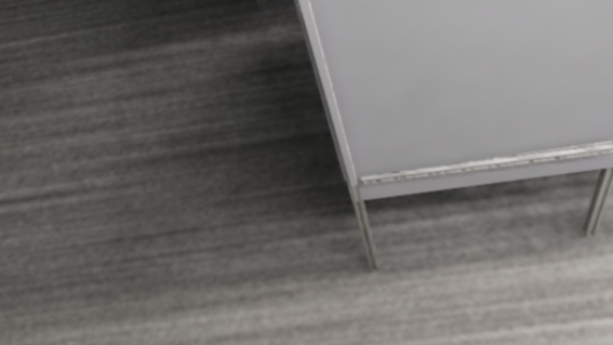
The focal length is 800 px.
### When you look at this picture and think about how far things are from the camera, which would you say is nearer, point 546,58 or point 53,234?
Point 546,58

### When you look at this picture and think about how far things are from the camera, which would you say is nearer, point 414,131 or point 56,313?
Point 414,131

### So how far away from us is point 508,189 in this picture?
2.99 meters

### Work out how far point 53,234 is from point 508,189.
1.82 meters

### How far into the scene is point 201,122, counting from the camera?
3.38 meters

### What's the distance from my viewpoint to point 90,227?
3.24 meters

